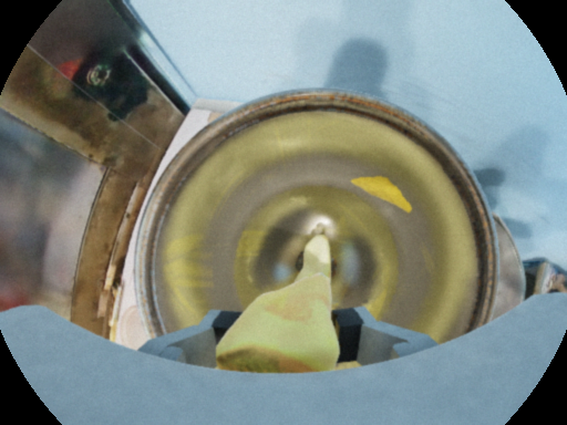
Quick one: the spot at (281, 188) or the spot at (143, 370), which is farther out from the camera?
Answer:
spot at (281, 188)
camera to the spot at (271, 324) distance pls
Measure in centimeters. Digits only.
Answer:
6.0
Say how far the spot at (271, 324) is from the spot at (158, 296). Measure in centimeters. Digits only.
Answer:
17.3
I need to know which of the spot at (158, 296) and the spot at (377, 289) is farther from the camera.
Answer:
spot at (377, 289)
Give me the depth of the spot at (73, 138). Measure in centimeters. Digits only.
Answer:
27.7
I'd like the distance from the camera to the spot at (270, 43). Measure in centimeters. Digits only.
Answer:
33.6
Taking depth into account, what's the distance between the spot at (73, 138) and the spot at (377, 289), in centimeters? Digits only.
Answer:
70.9
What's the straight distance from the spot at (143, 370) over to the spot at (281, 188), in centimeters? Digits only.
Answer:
35.3
